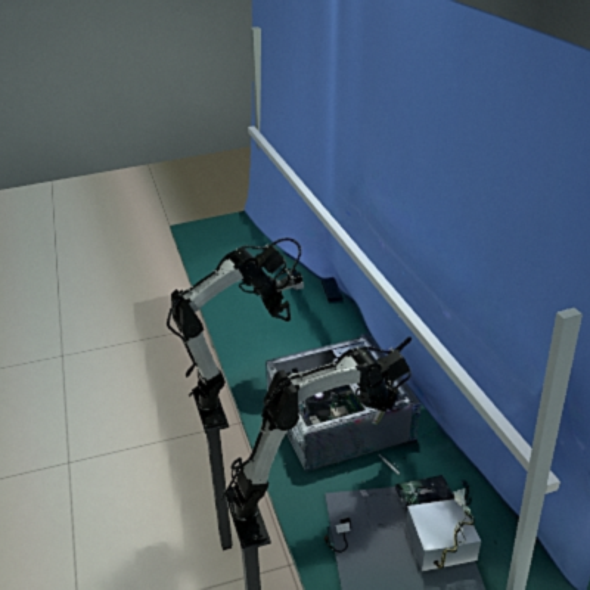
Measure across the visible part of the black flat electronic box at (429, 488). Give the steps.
Actual size ≈ 14.9 cm
Edges: (399, 497), (448, 484)
Size in pixels = √((448 - 399)² + (497 - 484)²) = 51 px
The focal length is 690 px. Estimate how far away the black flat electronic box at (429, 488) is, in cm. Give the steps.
Depth = focal length × actual size / size in pixels = 690 × 14.9 / 51 = 201.6 cm
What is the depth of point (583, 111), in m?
1.35
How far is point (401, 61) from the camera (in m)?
1.97
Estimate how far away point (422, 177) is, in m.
2.00
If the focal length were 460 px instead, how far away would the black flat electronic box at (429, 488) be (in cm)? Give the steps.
Depth = focal length × actual size / size in pixels = 460 × 14.9 / 51 = 134.4 cm
